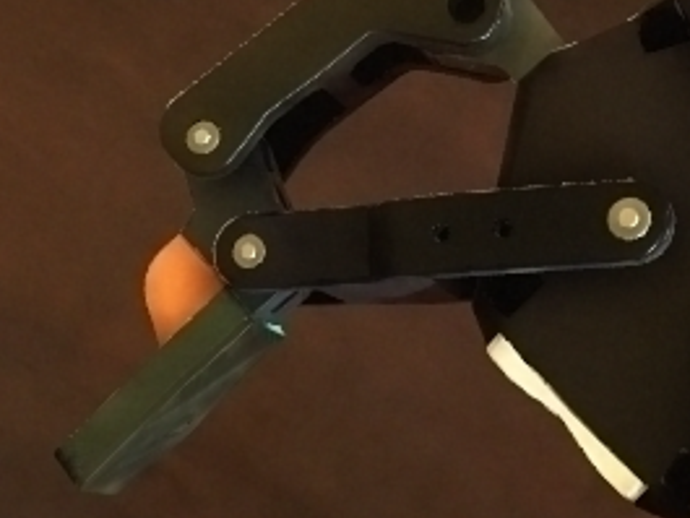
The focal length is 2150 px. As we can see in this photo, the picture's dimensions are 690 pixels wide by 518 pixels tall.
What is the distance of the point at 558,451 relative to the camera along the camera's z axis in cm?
56.9

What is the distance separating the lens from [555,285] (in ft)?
1.027

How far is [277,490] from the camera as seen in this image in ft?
1.746

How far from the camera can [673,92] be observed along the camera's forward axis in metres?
0.313

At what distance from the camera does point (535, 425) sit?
57.1 cm

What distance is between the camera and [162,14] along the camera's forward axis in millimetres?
604

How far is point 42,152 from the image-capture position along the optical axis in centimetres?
56.3

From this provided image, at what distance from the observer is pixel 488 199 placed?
1.016 ft

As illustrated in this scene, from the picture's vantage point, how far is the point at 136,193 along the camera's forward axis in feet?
1.859
